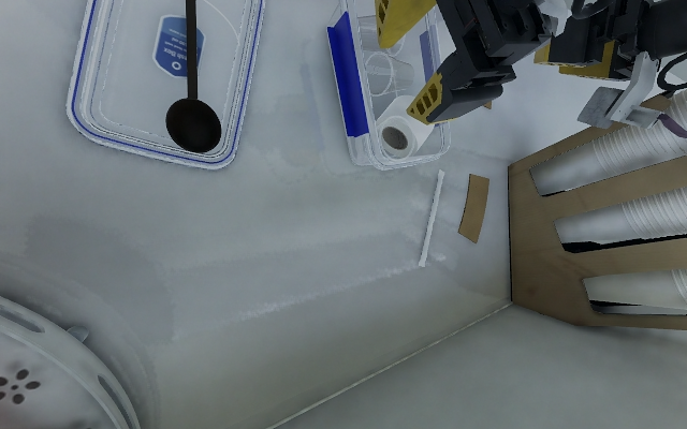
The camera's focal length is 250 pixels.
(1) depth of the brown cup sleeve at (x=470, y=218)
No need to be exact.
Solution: 45 centimetres
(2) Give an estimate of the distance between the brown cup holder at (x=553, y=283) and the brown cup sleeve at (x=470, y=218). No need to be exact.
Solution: 19 centimetres
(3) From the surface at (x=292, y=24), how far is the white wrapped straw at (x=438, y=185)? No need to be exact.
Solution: 29 centimetres
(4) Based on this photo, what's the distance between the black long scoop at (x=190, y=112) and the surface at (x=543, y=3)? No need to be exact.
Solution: 27 centimetres
